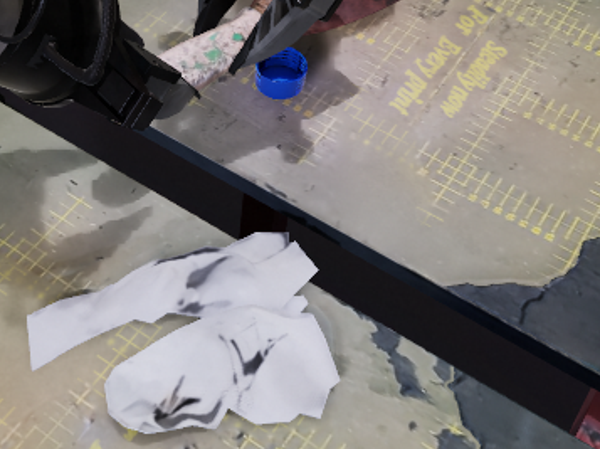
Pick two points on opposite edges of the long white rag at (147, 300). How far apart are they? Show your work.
True span ≈ 19.6 cm
Endpoints: (28, 330), (310, 260)
Span in the image = √((310 − 28)² + (330 − 260)²) = 291 px
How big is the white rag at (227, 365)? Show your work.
True span ≈ 14.3 cm
Endpoints: (107, 379), (330, 354)
Span in the image = √((330 − 107)² + (379 − 354)²) = 224 px
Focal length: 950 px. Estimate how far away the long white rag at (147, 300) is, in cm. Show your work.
Depth = focal length × true span ÷ span in the image = 950 × 19.6 ÷ 291 = 64.0 cm
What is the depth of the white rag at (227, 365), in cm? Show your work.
Depth = focal length × true span ÷ span in the image = 950 × 14.3 ÷ 224 = 60.6 cm
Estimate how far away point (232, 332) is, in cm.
61.1
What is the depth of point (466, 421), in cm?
59.3
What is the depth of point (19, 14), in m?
0.43
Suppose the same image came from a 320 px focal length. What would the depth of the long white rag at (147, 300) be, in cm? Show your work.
Depth = focal length × true span ÷ span in the image = 320 × 19.6 ÷ 291 = 21.6 cm
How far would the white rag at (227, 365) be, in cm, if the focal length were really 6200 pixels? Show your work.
Depth = focal length × true span ÷ span in the image = 6200 × 14.3 ÷ 224 = 395.8 cm
